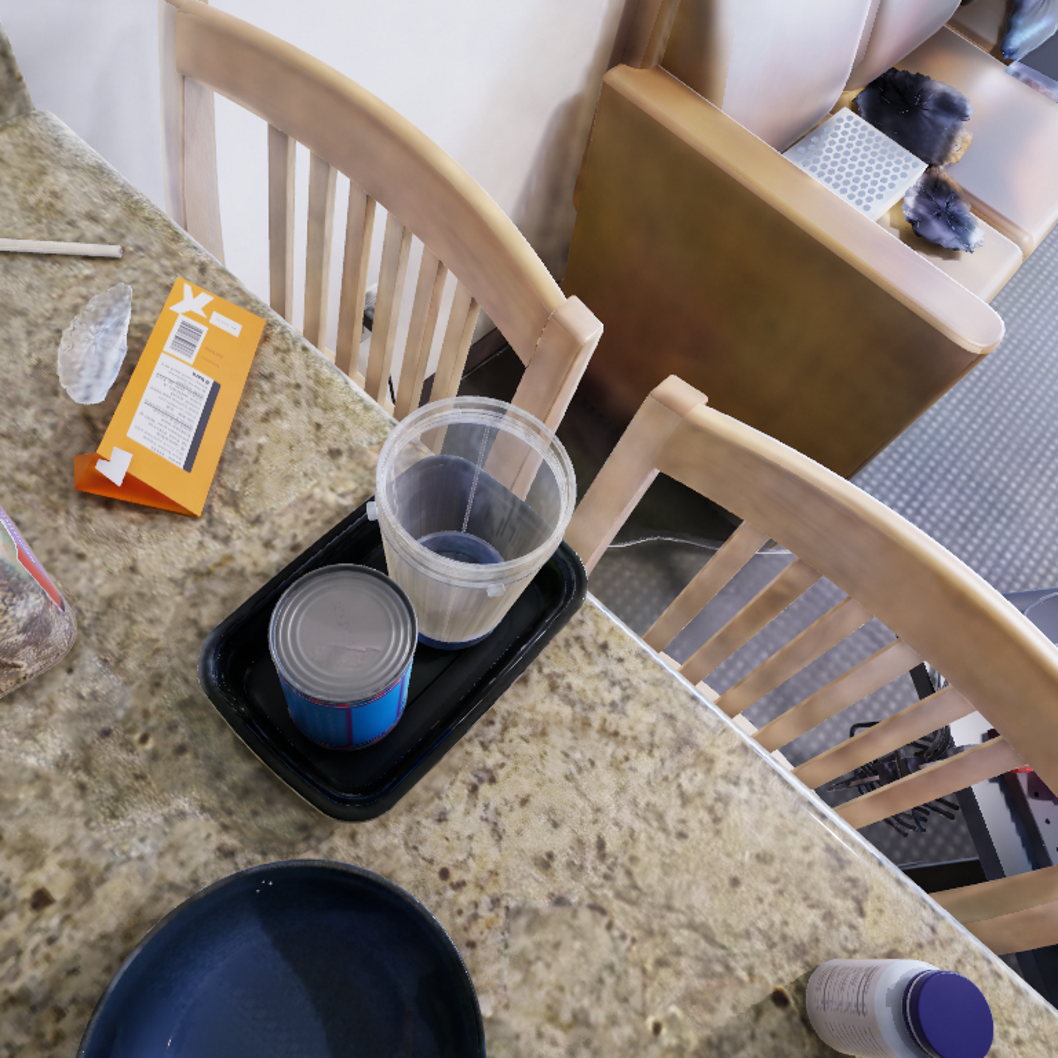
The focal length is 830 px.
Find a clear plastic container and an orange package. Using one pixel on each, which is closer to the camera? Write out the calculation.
Clear plastic container: at (493, 470), depth ≈ 48.7 cm
Orange package: at (178, 411), depth ≈ 55.0 cm
Compare the depths: 48.7 < 55.0
Closer to the camera: clear plastic container
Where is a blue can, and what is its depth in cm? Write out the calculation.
Location: (340, 608)
Opposite edges: (271, 657), (412, 657)
Apparent size = 412 - 271 = 141 px
Real size ≈ 6.8 cm
Depth = focal length · real size / apparent size = 830 · 6.8 / 141 = 40.0 cm
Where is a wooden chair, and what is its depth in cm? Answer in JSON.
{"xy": [959, 608], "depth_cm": 55.0}
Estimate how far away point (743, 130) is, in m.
1.297
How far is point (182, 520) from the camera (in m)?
0.549
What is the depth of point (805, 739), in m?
1.578
